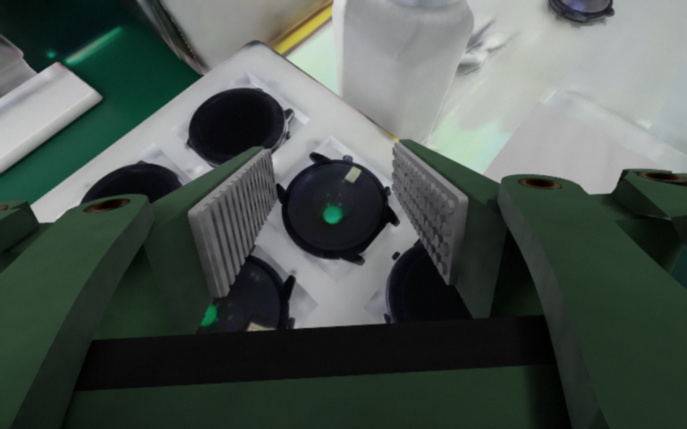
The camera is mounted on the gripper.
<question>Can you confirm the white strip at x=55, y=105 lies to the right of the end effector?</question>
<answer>No</answer>
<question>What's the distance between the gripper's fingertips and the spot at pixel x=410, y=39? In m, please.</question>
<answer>0.063 m</answer>
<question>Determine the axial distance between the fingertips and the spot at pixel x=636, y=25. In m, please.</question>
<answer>0.169 m</answer>
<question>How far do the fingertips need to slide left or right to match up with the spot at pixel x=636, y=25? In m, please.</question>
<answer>0.267 m right</answer>
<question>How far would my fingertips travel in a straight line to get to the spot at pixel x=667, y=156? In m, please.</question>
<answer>0.240 m</answer>
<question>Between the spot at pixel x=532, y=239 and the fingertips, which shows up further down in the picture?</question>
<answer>The spot at pixel x=532, y=239</answer>
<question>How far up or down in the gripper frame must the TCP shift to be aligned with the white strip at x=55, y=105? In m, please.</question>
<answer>0.022 m up</answer>
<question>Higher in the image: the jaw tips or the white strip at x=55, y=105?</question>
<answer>The white strip at x=55, y=105</answer>
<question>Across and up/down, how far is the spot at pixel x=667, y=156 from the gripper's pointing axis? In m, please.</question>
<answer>0.229 m right and 0.010 m down</answer>
